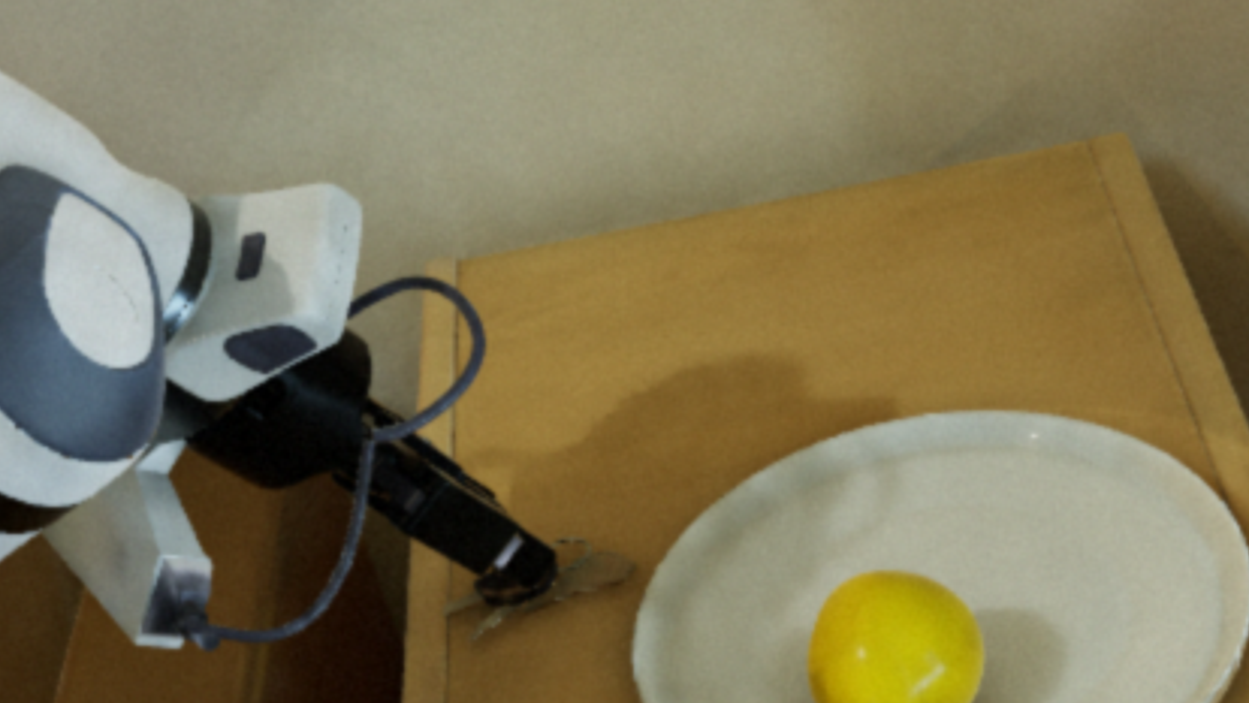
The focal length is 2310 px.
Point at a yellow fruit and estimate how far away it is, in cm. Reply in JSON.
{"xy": [894, 698], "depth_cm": 89.8}
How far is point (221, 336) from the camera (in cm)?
84.2
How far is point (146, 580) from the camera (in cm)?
85.3
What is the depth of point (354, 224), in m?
0.865
